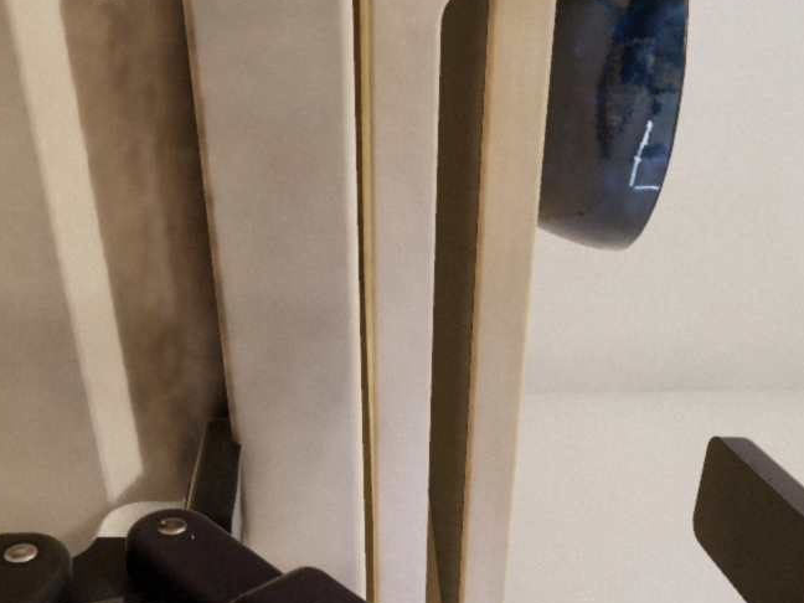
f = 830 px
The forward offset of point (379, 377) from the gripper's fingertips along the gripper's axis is 0.123 meters.
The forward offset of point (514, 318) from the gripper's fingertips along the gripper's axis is 0.142 meters.
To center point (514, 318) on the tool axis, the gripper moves 0.045 meters right and 0.017 meters down.
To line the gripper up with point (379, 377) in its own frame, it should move 0.007 meters left and 0.034 meters down.
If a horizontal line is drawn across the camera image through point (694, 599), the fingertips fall above it.
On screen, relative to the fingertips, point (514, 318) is higher.
